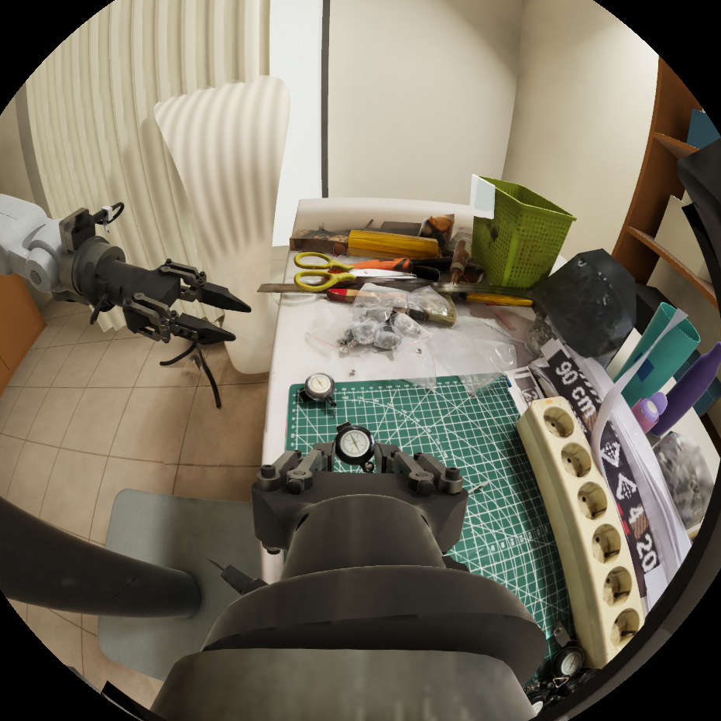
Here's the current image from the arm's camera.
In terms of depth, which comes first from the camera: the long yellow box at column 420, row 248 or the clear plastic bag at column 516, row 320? the clear plastic bag
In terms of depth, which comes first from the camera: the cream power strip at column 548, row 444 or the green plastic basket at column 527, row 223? the cream power strip
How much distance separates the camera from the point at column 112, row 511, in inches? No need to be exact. 23 in
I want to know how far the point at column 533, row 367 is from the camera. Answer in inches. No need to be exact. 13 in
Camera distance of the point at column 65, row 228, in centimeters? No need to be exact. 17 cm
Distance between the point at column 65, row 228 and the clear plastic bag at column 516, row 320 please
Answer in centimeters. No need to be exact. 60 cm
